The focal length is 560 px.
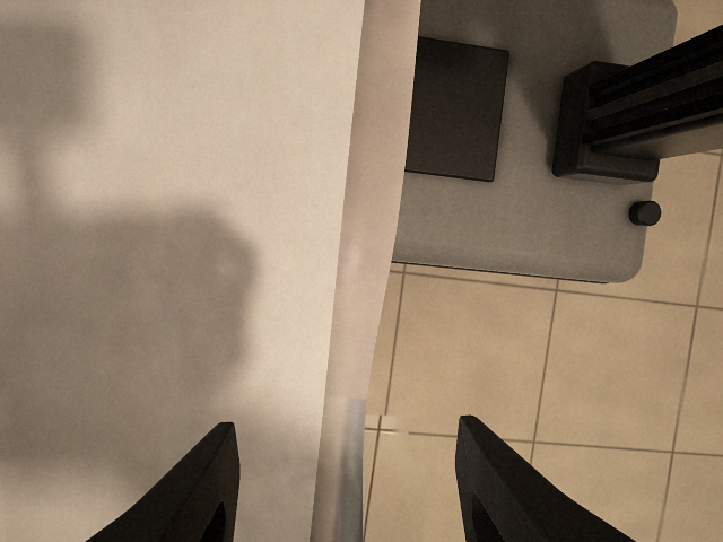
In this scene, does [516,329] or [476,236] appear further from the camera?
[516,329]

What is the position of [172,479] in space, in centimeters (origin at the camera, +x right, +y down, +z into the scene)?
(-2.9, 3.2, 8.5)

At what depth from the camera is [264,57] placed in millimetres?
240

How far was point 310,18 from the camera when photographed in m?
0.24

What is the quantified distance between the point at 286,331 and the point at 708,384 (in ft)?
3.98

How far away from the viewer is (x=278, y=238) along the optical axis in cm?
24.7

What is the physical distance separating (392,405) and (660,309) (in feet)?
1.92

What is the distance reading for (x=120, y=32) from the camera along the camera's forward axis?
23.1cm

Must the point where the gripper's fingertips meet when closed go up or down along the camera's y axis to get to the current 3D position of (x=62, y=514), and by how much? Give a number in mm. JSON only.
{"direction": "down", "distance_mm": 72}

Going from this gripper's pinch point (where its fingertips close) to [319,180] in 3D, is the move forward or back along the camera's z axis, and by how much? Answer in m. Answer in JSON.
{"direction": "forward", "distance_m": 0.134}

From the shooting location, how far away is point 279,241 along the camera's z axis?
9.72 inches

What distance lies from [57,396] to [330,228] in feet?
0.46

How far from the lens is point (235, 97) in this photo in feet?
0.79

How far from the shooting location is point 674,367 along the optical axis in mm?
1156

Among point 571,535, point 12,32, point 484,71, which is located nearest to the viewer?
point 571,535

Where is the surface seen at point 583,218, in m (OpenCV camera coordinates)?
(0.354, -0.084, 0.886)

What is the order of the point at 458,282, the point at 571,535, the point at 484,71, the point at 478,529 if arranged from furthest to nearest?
the point at 458,282 > the point at 484,71 > the point at 478,529 > the point at 571,535

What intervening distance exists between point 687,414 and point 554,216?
61.8 centimetres

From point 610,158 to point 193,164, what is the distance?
27.90 inches

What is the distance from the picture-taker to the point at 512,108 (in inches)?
33.66

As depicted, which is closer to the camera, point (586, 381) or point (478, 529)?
point (478, 529)

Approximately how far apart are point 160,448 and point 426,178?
2.180 feet

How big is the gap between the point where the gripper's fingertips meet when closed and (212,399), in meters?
0.15

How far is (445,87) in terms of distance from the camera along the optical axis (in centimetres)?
83.1

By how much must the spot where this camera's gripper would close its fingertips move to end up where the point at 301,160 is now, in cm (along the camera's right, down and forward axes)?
(-2.4, -8.4, 13.2)

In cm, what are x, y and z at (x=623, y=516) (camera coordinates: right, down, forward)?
(55.0, 51.7, 117.0)
